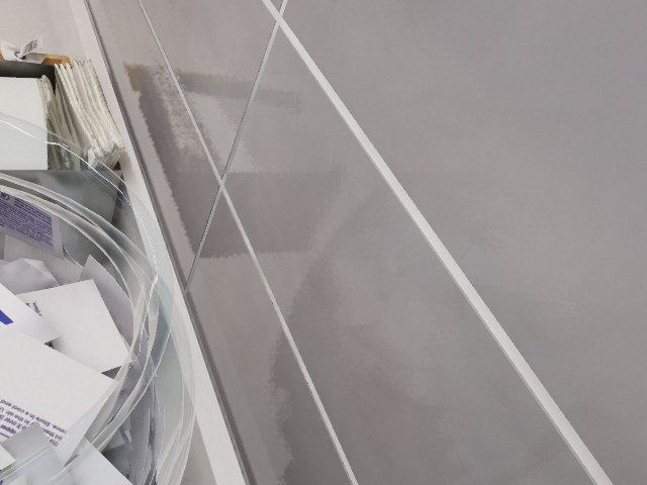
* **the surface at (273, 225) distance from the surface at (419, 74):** 0.11 m
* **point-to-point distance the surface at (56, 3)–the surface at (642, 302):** 0.75 m
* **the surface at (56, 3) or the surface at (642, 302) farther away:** the surface at (56, 3)
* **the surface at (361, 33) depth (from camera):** 0.20 m
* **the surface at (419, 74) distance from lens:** 0.17 m
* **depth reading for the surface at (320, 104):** 0.22 m
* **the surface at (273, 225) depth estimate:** 0.26 m
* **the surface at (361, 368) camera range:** 0.21 m
